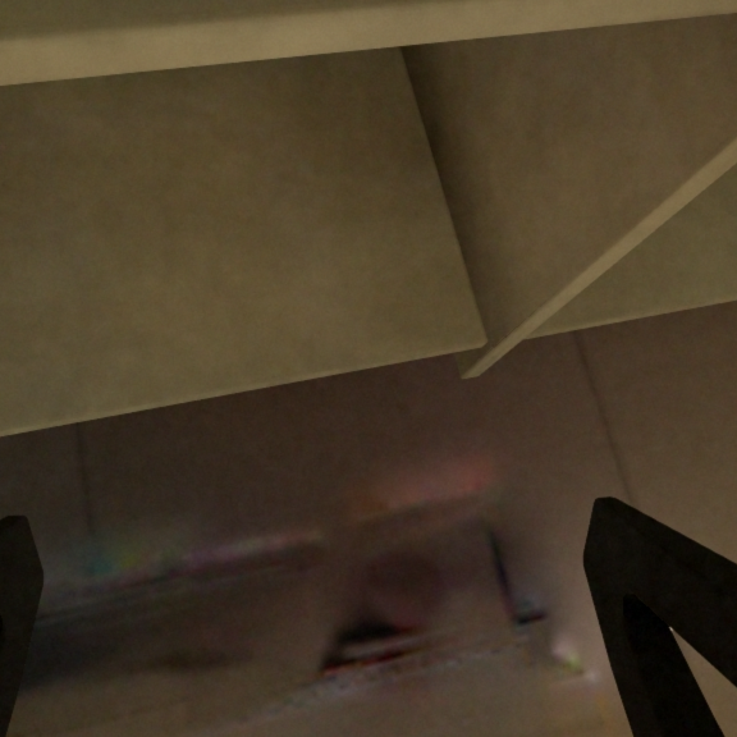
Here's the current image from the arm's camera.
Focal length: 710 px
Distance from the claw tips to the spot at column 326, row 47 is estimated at 16 centimeters.
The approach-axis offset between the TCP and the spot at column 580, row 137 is 36 centimeters.
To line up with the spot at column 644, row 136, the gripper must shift right.
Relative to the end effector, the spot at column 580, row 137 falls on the right.
